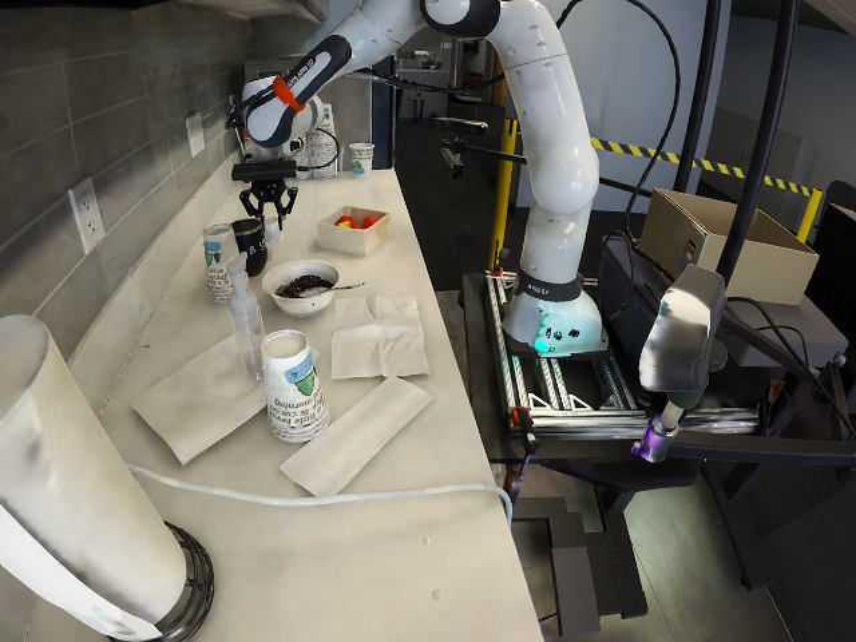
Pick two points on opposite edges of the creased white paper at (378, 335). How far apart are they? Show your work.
Real size ≈ 16.1 cm
Endpoints: (331, 337), (423, 334)
Size in pixels = √((423 − 331)² + (337 − 334)²) = 92 px
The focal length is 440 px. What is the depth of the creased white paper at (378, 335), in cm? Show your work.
Depth = focal length × real size / size in pixels = 440 × 16.1 / 92 = 77.0 cm
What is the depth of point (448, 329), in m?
2.255
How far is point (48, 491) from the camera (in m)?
0.190
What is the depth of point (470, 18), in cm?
53.1
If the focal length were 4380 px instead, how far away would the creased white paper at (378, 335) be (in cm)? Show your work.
Depth = focal length × real size / size in pixels = 4380 × 16.1 / 92 = 766.5 cm
